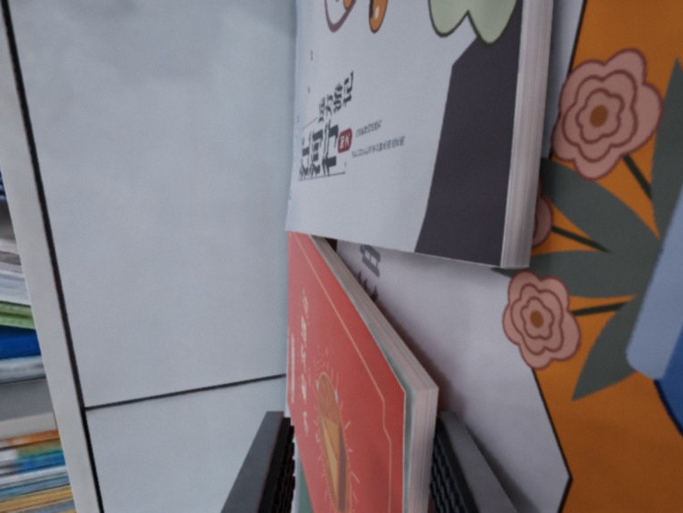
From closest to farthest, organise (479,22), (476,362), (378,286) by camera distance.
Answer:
1. (479,22)
2. (476,362)
3. (378,286)

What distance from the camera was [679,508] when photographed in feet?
0.20

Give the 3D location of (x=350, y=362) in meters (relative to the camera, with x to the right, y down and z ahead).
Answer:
(0.003, 0.037, 0.152)

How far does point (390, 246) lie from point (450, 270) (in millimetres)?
17

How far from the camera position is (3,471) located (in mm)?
407

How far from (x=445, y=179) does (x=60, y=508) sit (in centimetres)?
53.4

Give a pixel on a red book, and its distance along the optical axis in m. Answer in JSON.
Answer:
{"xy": [348, 386], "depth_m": 0.159}

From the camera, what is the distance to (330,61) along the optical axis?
0.614ft

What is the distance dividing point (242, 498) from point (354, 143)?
11.2 centimetres

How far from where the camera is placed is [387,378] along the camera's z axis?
11.1 cm

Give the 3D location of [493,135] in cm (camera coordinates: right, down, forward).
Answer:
(2.7, -2.2, 7.8)

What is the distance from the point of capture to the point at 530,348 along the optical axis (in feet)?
0.28

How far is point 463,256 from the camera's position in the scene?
0.08 metres

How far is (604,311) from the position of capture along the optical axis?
71 mm

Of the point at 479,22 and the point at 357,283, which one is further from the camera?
the point at 357,283

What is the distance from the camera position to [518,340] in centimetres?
9.0

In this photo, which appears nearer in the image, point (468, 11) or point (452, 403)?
point (468, 11)

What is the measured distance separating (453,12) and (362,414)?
11.7 cm
